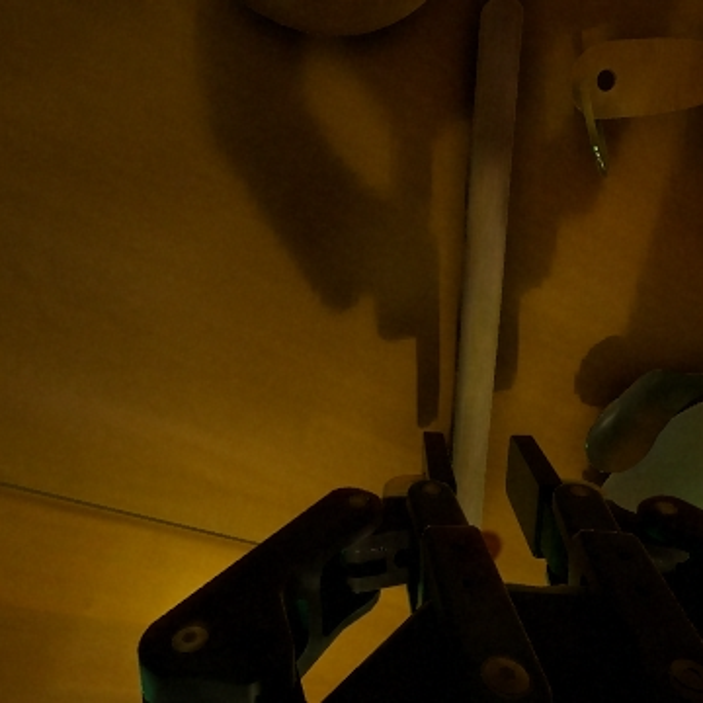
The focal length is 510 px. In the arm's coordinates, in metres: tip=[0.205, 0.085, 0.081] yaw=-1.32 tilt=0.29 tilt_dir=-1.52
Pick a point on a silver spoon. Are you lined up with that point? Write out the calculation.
Silver spoon: at (657, 401)
Spot straight below the gripper: (468, 453)
Offset right in the picture ~ 0.087 m
Offset up in the picture ~ 0.008 m
Picture right, in the arm's axes = (cos(yaw), sin(yaw)) = (cos(-1.32), sin(-1.32)) = (0.248, -0.969)
Picture up, in the arm's axes = (-sin(yaw), cos(yaw)) = (0.969, 0.248)
Move = offset right * picture right + offset up * picture up = 0.087 * (0.248, -0.969) + 0.008 * (0.969, 0.248) = (0.029, -0.082) m
Goal = tip + move = (0.205, 0.085) + (0.029, -0.082) = (0.234, 0.003) m
Length of the move = sqrt(0.029**2 + (-0.082)**2) = 0.087 m
Lined up (within 0.02 m)? 0.087 >= 0.02, so no
